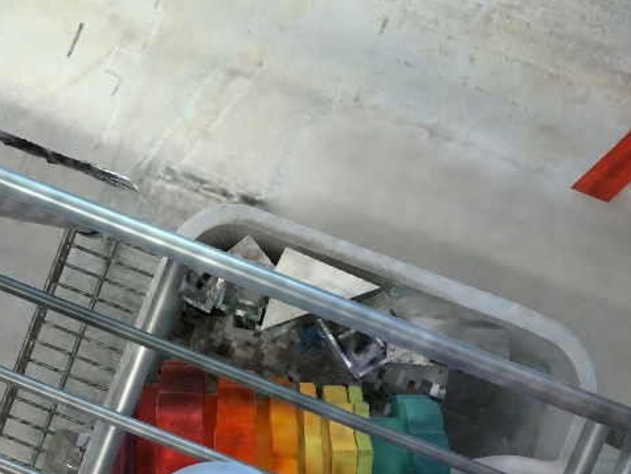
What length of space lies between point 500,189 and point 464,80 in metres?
0.127

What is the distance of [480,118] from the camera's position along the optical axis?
0.924m

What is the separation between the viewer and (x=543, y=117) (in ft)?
3.054

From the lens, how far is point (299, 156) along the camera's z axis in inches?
35.60

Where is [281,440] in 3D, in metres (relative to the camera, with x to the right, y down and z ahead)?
(-0.023, 0.137, 0.531)

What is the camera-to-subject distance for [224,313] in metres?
0.635

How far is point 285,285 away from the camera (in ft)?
0.584

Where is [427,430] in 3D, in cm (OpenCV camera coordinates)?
(7.8, 13.6, 56.5)

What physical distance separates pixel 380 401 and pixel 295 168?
0.319 meters

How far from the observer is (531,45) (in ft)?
3.057

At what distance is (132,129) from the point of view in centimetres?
88.8

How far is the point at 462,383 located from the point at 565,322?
207 millimetres

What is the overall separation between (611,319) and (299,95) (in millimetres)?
425

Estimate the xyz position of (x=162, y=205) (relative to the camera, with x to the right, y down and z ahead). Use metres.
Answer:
(-0.173, -0.035, 0.888)

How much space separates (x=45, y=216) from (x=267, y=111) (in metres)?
0.410

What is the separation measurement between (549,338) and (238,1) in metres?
0.503

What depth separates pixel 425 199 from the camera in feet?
3.006

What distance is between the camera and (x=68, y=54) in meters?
0.883
